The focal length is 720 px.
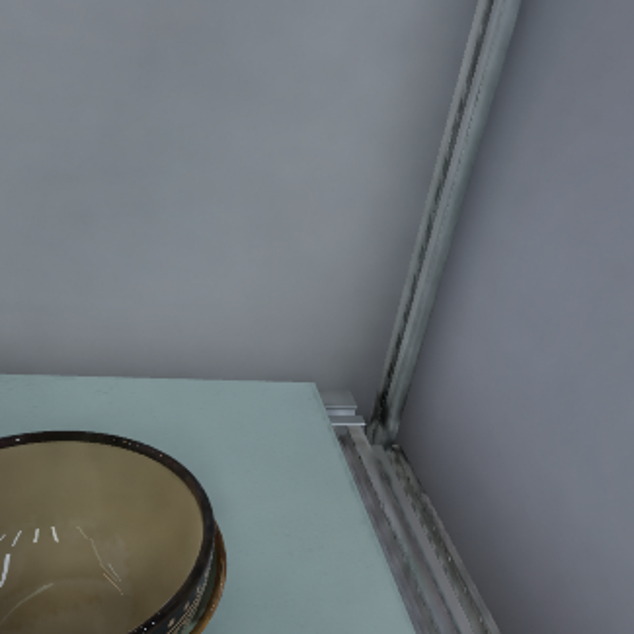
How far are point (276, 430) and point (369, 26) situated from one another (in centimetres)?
23.0

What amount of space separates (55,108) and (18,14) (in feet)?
0.14

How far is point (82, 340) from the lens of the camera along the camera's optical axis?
1.517 feet

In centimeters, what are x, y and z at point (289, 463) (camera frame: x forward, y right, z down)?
(40.9, -1.5, 8.5)

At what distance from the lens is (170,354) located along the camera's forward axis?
1.577 ft

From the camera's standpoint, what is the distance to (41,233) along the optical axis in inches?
16.79

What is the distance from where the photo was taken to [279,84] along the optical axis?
1.366ft

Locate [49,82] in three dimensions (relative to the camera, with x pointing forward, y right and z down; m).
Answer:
(0.393, -0.127, -0.110)

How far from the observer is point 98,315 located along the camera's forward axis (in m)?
0.46

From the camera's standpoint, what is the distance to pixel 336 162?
17.49 inches

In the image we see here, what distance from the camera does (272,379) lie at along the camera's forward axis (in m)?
0.51

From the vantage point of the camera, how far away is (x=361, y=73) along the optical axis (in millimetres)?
423

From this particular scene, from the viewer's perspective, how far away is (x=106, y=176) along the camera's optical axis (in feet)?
1.38

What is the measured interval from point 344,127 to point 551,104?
0.399 feet

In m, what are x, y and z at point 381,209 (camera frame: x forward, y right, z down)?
(0.465, 0.042, -0.065)
